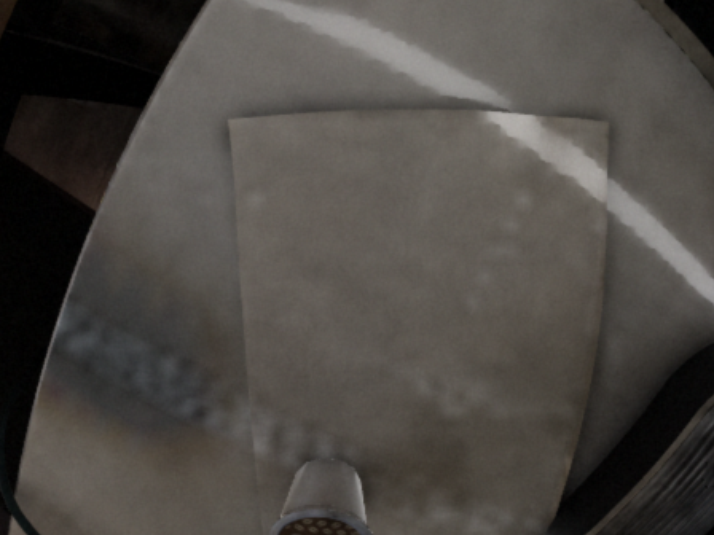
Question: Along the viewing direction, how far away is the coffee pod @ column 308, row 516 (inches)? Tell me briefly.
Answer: The coffee pod @ column 308, row 516 has a depth from the camera of 6.7 inches.

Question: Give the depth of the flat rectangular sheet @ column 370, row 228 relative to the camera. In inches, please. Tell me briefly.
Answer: The z-distance from the camera to the flat rectangular sheet @ column 370, row 228 is 7.2 inches.

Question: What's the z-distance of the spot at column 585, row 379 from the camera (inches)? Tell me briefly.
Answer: The spot at column 585, row 379 is at a depth of 7.9 inches.

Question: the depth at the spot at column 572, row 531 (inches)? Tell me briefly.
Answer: From the viewpoint of this photo, the spot at column 572, row 531 is 8.1 inches away.

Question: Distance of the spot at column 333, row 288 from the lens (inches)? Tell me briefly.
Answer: Looking through the camera, the spot at column 333, row 288 is about 7.5 inches away.

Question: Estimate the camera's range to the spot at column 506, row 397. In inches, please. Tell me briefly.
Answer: The spot at column 506, row 397 has a depth from the camera of 8.1 inches.

